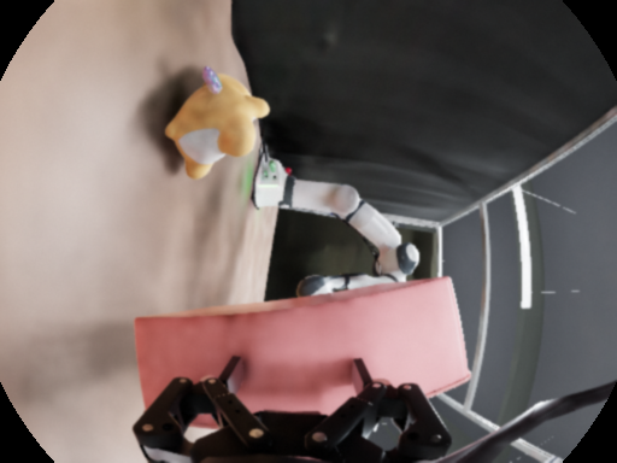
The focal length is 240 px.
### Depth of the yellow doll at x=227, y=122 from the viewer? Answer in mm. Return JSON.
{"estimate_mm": 288}

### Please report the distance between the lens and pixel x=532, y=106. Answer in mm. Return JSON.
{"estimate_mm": 428}

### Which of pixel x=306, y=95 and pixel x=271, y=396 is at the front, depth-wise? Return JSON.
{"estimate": "pixel x=271, y=396"}

